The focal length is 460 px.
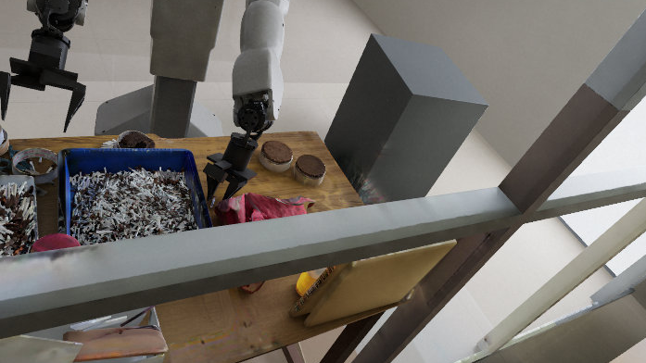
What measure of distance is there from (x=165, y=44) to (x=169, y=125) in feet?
1.013

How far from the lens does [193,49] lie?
1.331 meters

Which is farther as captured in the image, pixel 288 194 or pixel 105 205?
pixel 288 194

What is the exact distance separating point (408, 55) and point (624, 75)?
5.380 ft

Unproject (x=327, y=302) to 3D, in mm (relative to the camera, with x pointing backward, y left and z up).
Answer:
(-818, -8, -217)

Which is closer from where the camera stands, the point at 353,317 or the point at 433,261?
the point at 433,261

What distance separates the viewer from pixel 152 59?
1.325 meters

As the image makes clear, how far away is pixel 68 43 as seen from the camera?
0.817 m

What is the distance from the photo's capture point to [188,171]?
1.005 meters

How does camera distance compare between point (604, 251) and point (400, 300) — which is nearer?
point (400, 300)

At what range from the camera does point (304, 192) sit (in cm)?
116.2

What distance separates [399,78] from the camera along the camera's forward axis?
204.0 centimetres

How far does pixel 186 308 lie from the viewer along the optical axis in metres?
0.831

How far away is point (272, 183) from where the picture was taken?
3.755 ft

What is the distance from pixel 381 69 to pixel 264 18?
121.7cm

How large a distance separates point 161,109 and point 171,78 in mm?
126

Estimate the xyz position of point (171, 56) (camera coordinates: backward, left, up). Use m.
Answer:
(-1.329, 0.443, 0.368)

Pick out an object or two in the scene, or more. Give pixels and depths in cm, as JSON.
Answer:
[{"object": "filled ring", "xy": [314, 173], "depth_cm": 116.6}, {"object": "blue rectangular tub", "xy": [95, 157], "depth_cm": 93.9}]
